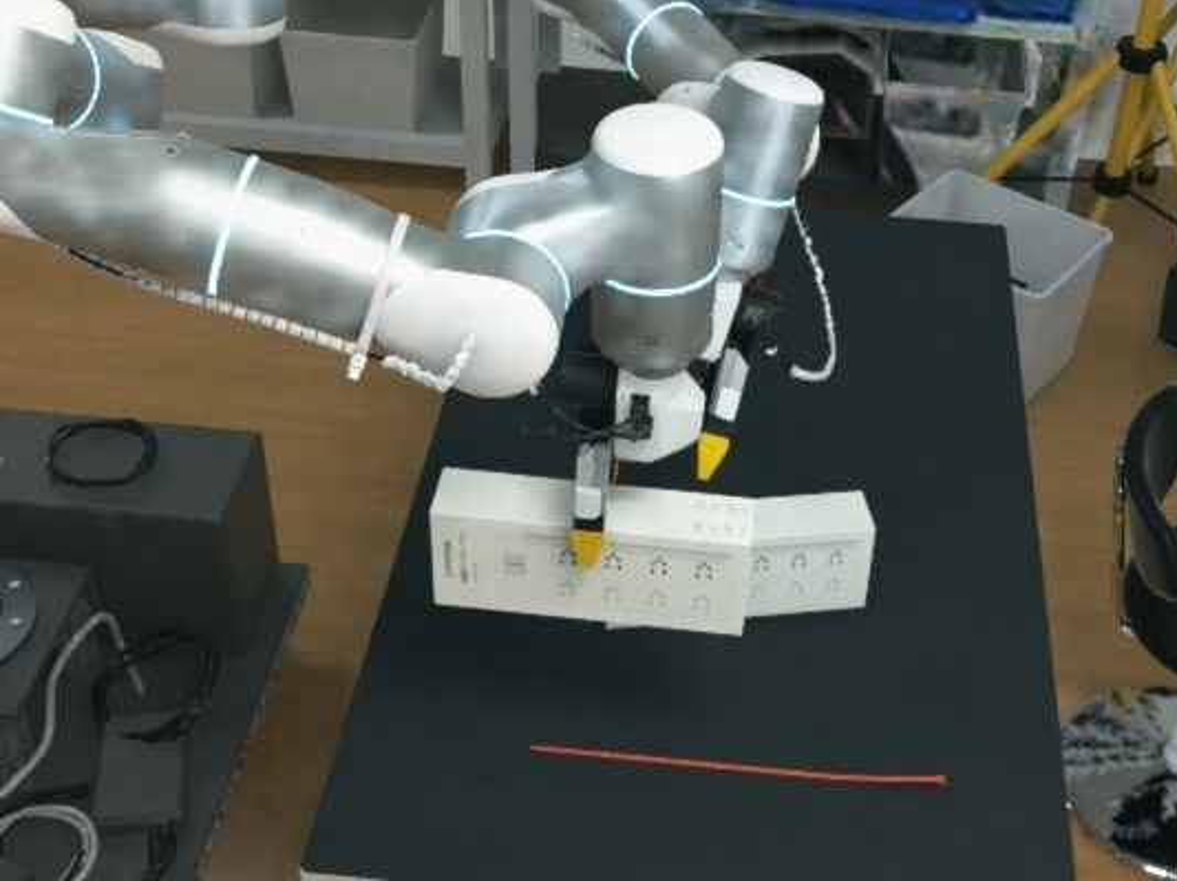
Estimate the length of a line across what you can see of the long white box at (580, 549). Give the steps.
Real span ≈ 27.8 cm
Edge pixels: (431, 534), (748, 567)
Span in the image = √((748 - 431)² + (567 - 534)²) = 319 px
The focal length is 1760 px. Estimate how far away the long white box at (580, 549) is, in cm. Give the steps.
Distance from the camera = focal length × real span / span in the image = 1760 × 27.8 / 319 = 153.4 cm
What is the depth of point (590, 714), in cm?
174.7
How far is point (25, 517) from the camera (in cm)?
240.7
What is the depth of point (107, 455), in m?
2.474
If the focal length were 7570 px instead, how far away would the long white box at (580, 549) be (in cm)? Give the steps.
Distance from the camera = focal length × real span / span in the image = 7570 × 27.8 / 319 = 659.7 cm
